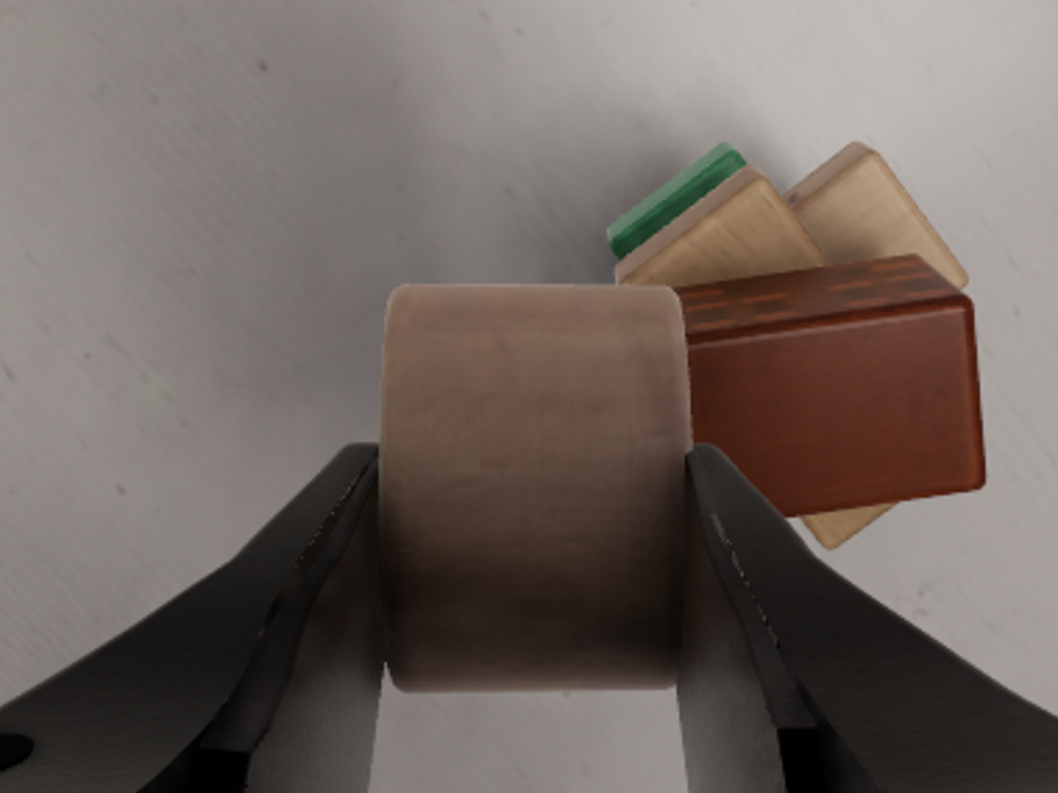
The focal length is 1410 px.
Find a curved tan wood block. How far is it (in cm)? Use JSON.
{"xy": [544, 516], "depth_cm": 13.0}
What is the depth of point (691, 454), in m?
0.132
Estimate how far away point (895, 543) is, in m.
0.370
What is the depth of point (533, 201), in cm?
34.0
